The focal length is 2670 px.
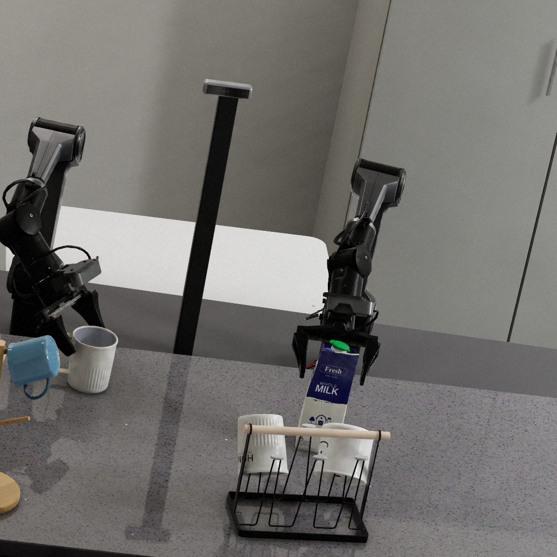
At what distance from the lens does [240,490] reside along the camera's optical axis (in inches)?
178.72

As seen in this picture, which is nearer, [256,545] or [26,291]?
[256,545]

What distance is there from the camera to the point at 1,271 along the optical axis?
529.1 cm

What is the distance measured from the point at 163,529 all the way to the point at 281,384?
607 millimetres

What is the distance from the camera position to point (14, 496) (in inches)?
171.92

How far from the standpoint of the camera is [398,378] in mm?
5177

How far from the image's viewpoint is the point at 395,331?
5.357 metres

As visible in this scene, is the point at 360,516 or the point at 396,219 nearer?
the point at 360,516

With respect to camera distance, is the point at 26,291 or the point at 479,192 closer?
the point at 26,291

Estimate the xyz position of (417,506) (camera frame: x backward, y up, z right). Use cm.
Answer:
(-459.7, -39.3, 23.9)

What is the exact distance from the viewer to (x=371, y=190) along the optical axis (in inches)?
193.95

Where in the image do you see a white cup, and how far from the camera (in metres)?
(90, 371), 4.729 metres

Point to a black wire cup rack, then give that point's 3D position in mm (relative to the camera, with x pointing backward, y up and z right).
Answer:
(361, 434), at (-4423, -259, 138)

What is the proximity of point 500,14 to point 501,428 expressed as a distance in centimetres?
147.8

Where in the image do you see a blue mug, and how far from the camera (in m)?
(23, 357), 4.232 m

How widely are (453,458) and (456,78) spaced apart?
5.226 feet

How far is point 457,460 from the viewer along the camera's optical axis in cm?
477.1

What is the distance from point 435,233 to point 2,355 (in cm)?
224.1

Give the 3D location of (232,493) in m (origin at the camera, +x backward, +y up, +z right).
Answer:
(-4.506, -0.363, -0.077)

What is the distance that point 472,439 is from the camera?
485.3 cm
